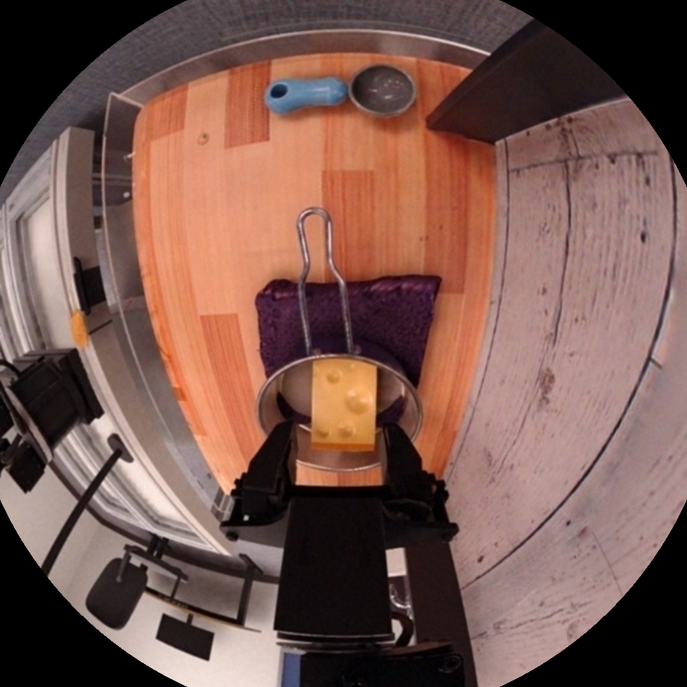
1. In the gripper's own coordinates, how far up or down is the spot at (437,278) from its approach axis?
8.4 cm up
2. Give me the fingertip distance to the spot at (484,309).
12.8 cm
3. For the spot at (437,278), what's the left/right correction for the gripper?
5.9 cm to the right
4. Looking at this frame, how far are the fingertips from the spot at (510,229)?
16.1 cm
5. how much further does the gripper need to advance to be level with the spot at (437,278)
4.2 cm
